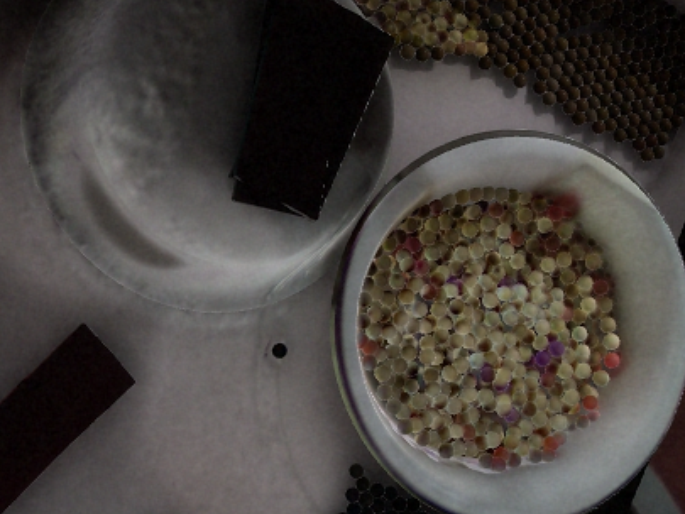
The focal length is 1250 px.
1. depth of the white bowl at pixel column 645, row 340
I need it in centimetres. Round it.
Its depth is about 37 centimetres.
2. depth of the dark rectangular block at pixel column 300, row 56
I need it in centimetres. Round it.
Its depth is about 32 centimetres.
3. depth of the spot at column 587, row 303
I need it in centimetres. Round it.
Its depth is about 37 centimetres.
